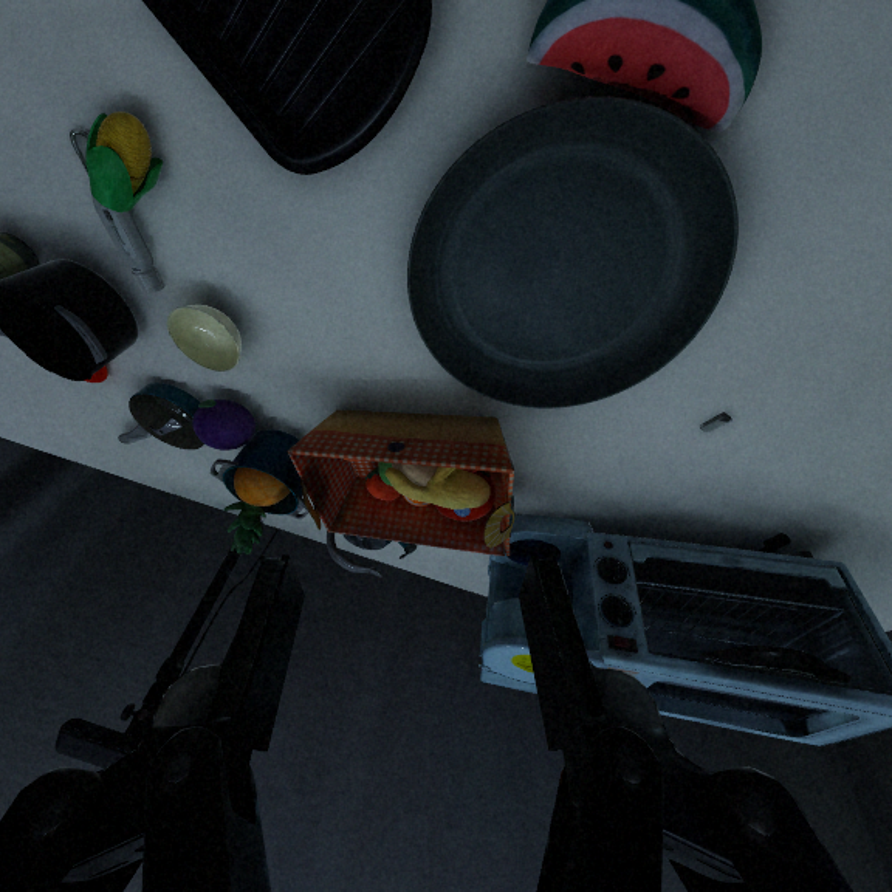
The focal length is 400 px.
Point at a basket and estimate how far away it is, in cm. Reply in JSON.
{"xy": [392, 445], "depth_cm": 45.4}
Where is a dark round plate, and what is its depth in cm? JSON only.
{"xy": [552, 257], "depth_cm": 34.1}
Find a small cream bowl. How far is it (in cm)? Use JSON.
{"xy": [203, 329], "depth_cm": 47.2}
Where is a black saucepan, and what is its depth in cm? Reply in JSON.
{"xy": [42, 299], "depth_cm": 38.8}
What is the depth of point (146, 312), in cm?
47.9
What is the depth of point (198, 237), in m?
0.396
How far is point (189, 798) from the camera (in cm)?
6.5
